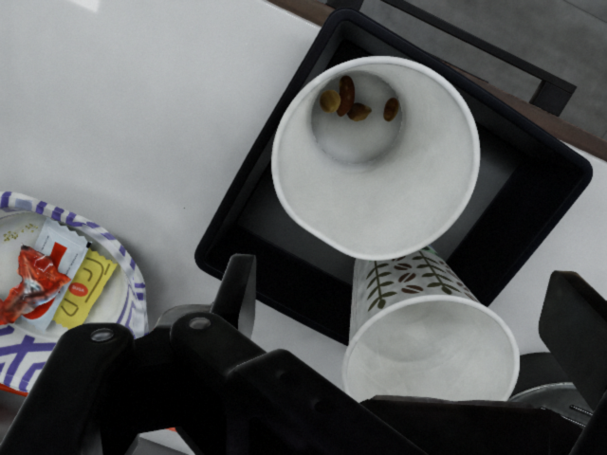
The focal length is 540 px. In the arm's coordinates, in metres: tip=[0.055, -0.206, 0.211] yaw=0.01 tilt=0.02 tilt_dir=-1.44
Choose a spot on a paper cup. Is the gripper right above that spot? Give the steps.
Paper cup: at (402, 208)
Spot straight below the gripper: (351, 140)
Error right in the picture ~ 0.022 m
Error up in the picture ~ -0.017 m
Picture right, in the arm's axes = (cos(yaw), sin(yaw)) = (cos(0.01), sin(0.01)) = (1.000, 0.010)
Picture up, in the arm's axes = (-sin(yaw), cos(yaw)) = (-0.010, 1.000)
Move = error right * picture right + error up * picture up = 0.022 * (1.000, 0.010) + (-0.017) * (-0.010, 1.000) = (0.022, -0.017) m
New position = tip + move = (0.055, -0.206) + (0.022, -0.017) = (0.077, -0.223) m
Length of the move = sqrt(0.022**2 + (-0.017)**2) = 0.028 m
Lined up (within 0.02 m)? 0.028 >= 0.02, so no
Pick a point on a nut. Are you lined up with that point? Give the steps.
Nut: at (391, 105)
Spot straight below the gripper: (351, 140)
Error right in the picture ~ 0.021 m
Error up in the picture ~ 0.024 m
Picture right, in the arm's axes = (cos(yaw), sin(yaw)) = (cos(0.01), sin(0.01)) = (1.000, 0.010)
Picture up, in the arm's axes = (-sin(yaw), cos(yaw)) = (-0.010, 1.000)
Move = error right * picture right + error up * picture up = 0.021 * (1.000, 0.010) + 0.024 * (-0.010, 1.000) = (0.021, 0.024) m
New position = tip + move = (0.055, -0.206) + (0.021, 0.024) = (0.076, -0.182) m
Length of the move = sqrt(0.021**2 + 0.024**2) = 0.032 m
Lined up (within 0.02 m)? 0.032 >= 0.02, so no
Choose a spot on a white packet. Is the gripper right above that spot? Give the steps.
White packet: at (70, 250)
Spot straight below the gripper: (351, 140)
Error right in the picture ~ -0.186 m
Error up in the picture ~ -0.086 m
Picture right, in the arm's axes = (cos(yaw), sin(yaw)) = (cos(0.01), sin(0.01)) = (1.000, 0.010)
Picture up, in the arm's axes = (-sin(yaw), cos(yaw)) = (-0.010, 1.000)
Move = error right * picture right + error up * picture up = -0.186 * (1.000, 0.010) + (-0.086) * (-0.010, 1.000) = (-0.185, -0.088) m
New position = tip + move = (0.055, -0.206) + (-0.185, -0.088) = (-0.130, -0.294) m
Length of the move = sqrt((-0.185)**2 + (-0.088)**2) = 0.205 m
Lined up (within 0.02 m)? 0.205 >= 0.02, so no
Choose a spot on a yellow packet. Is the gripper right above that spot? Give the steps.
Yellow packet: at (79, 308)
Spot straight below the gripper: (351, 140)
Error right in the picture ~ -0.186 m
Error up in the picture ~ -0.133 m
Picture right, in the arm's axes = (cos(yaw), sin(yaw)) = (cos(0.01), sin(0.01)) = (1.000, 0.010)
Picture up, in the arm's axes = (-sin(yaw), cos(yaw)) = (-0.010, 1.000)
Move = error right * picture right + error up * picture up = -0.186 * (1.000, 0.010) + (-0.133) * (-0.010, 1.000) = (-0.185, -0.135) m
New position = tip + move = (0.055, -0.206) + (-0.185, -0.135) = (-0.130, -0.341) m
Length of the move = sqrt((-0.185)**2 + (-0.135)**2) = 0.229 m
Lined up (within 0.02 m)? 0.229 >= 0.02, so no
